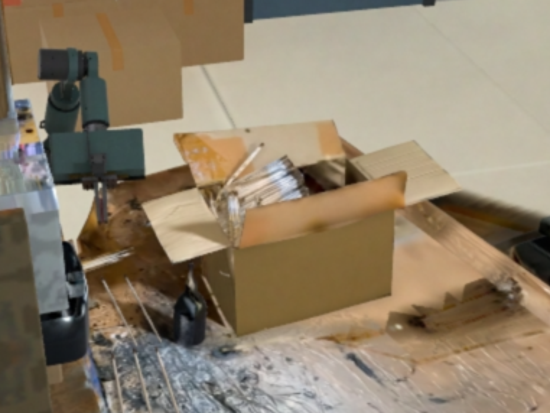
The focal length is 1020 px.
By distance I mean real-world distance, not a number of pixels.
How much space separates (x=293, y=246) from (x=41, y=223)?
557mm

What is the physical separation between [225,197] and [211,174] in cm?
4.7

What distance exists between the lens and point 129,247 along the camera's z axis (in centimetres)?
187.8

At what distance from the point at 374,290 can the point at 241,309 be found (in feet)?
0.812

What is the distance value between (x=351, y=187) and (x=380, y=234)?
15.8cm

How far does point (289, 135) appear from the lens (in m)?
1.852

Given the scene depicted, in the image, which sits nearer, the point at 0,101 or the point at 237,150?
the point at 0,101

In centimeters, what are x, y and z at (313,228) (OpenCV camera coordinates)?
(6.2, 3.6, 162.5)

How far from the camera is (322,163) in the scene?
182.8 centimetres

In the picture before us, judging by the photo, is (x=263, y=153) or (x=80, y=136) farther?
(x=263, y=153)

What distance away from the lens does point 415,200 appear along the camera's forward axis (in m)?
1.704

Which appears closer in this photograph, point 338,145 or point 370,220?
point 370,220

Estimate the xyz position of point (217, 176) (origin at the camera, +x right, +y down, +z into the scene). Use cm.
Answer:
(-10.0, -5.1, 177.0)

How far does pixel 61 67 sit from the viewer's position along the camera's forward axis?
5.661 ft

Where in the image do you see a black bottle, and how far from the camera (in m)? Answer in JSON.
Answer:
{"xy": [185, 331], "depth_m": 1.625}

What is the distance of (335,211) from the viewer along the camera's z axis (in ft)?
5.290

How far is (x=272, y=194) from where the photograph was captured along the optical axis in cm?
176.2

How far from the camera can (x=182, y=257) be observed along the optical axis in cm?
158.3
